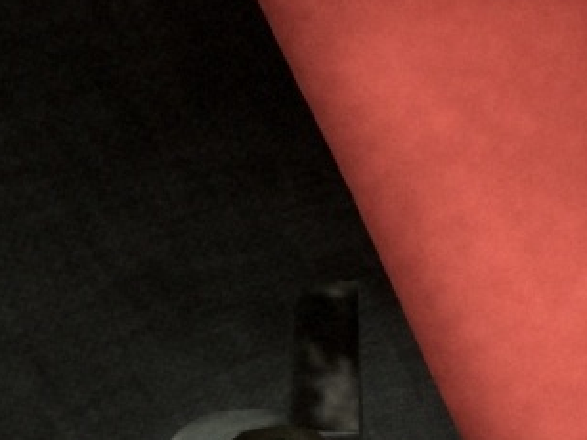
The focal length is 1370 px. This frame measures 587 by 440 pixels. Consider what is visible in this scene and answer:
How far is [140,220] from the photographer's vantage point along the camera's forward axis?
19.8 centimetres

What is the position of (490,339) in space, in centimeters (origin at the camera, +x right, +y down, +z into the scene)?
(1.7, 1.0, 11.6)

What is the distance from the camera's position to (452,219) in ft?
0.366

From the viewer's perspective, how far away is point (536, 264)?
0.372 ft

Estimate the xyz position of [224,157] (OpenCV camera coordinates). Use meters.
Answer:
(-0.009, -0.008, 0.188)

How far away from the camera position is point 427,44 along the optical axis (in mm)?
107

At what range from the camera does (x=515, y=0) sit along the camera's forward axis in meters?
0.108

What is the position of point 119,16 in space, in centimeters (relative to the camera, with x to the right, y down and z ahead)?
(-2.1, -2.4, 16.4)

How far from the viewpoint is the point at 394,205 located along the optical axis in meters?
0.113

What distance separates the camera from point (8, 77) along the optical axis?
0.565 feet

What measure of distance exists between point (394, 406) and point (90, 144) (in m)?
0.092

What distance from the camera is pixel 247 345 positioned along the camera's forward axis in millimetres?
226

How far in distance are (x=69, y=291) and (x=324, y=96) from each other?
0.346 feet

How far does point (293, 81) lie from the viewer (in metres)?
0.176
